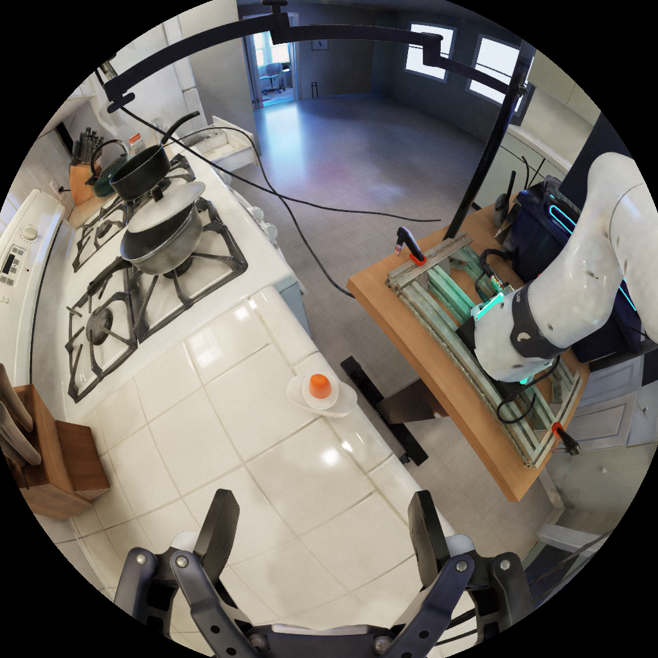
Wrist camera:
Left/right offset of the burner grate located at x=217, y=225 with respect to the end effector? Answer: 20.1 centimeters to the left
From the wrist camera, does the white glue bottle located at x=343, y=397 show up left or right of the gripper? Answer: right
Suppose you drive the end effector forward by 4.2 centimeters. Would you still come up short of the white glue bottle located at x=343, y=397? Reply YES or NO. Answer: YES
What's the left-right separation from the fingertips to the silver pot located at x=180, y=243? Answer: 21.9 centimeters to the left
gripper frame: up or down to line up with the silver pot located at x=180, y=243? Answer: up
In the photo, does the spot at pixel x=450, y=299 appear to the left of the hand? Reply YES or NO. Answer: NO
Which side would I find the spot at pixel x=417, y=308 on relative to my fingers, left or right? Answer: right
